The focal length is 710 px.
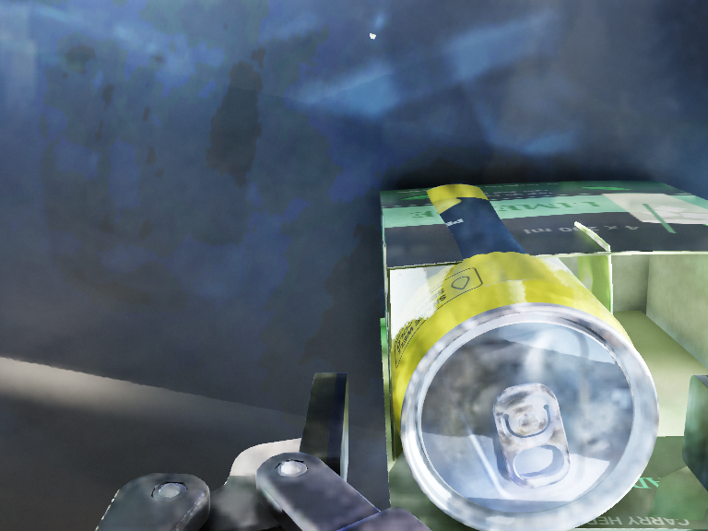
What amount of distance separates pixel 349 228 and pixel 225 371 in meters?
0.084

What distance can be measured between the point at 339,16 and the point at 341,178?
61 millimetres

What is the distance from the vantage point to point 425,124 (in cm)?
27.6

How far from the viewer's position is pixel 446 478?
0.154 m

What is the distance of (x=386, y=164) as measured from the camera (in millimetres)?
280

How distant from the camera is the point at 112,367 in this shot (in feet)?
1.008

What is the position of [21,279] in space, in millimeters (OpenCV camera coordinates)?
(-139, 6, 297)

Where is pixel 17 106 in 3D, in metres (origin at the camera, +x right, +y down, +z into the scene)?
(-0.131, -0.062, 0.278)

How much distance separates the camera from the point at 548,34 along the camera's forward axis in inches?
10.45

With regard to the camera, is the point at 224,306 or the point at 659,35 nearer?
the point at 659,35

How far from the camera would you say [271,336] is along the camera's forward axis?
30.2cm

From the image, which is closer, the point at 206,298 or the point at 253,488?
the point at 253,488

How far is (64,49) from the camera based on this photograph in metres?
0.271

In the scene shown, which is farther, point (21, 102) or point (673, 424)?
point (21, 102)

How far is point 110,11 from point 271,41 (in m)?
0.061

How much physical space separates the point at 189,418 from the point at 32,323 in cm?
7.8

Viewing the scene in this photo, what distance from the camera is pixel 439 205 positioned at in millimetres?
243

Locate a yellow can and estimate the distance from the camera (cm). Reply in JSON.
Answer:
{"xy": [509, 337], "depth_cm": 14.5}
